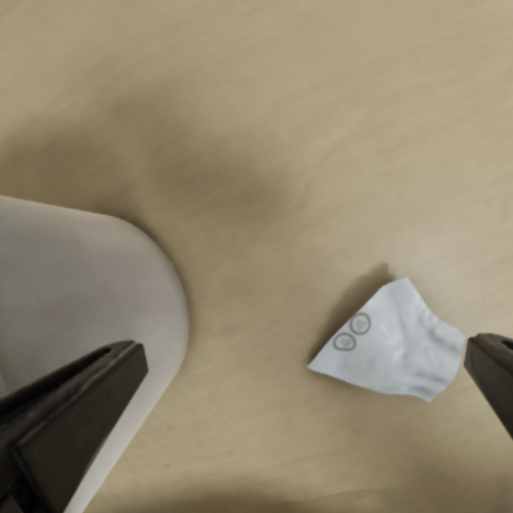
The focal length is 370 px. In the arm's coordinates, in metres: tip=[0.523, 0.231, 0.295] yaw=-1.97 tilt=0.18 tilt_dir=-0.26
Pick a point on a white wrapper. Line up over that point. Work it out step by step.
White wrapper: at (390, 336)
Spot straight below the gripper: (310, 272)
Error right in the image ≈ 0.060 m
Error up in the image ≈ -0.047 m
Image right, in the arm's axes = (cos(yaw), sin(yaw)) = (cos(-1.97), sin(-1.97)) = (-0.389, -0.921)
Image up, in the arm's axes = (-sin(yaw), cos(yaw)) = (0.921, -0.389)
Move = error right · image right + error up · image up = 0.060 · (-0.389, -0.921) + (-0.047) · (0.921, -0.389) = (-0.067, -0.037) m
Target = tip + move = (0.523, 0.231) + (-0.067, -0.037) = (0.456, 0.194) m
Length of the move = √((-0.067)² + (-0.037)²) = 0.077 m
Lined up before moving (within 0.02 m)? 0.077 ≥ 0.02, so no
